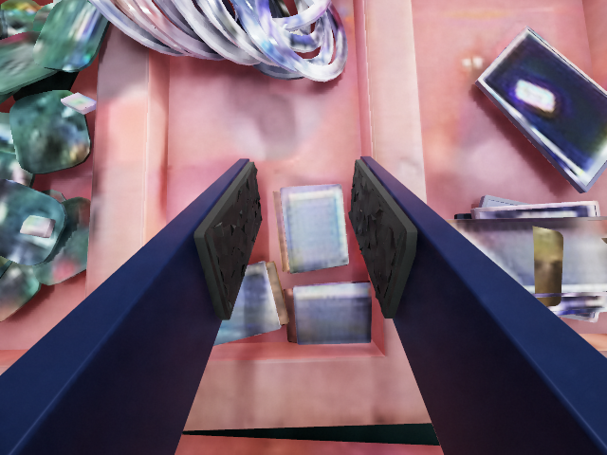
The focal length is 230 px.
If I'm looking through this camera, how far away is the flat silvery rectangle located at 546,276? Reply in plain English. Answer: I'd estimate 86 mm.
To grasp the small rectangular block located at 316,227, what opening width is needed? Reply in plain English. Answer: About 30 mm, judging by the image.
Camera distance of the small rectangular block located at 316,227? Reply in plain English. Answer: The camera is 100 mm from the small rectangular block located at 316,227.
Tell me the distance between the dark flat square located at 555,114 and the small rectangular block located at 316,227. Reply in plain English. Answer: Roughly 114 mm in a straight line.
